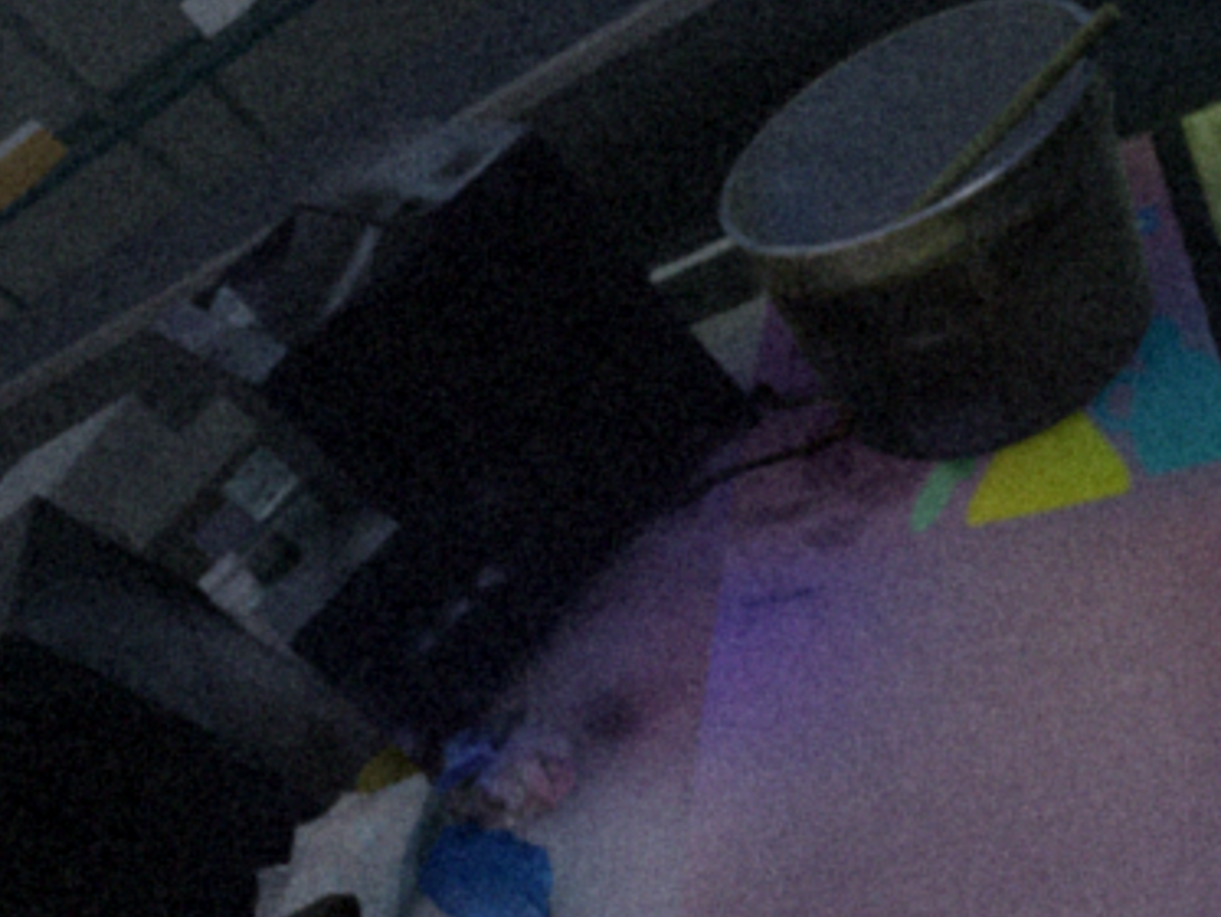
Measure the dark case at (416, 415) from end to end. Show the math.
Real size ≈ 20.4 cm
Endpoints: (226, 615), (605, 219)
Size in pixels = √((605 - 226)² + (615 - 219)²) = 548 px
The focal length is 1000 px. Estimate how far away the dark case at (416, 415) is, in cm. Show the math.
Distance from the camera = focal length × real size / size in pixels = 1000 × 20.4 / 548 = 37.2 cm
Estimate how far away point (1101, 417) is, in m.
0.331
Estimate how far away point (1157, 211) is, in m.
0.380
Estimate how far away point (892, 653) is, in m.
0.316
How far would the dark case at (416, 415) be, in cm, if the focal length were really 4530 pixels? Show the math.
Distance from the camera = focal length × real size / size in pixels = 4530 × 20.4 / 548 = 168.6 cm
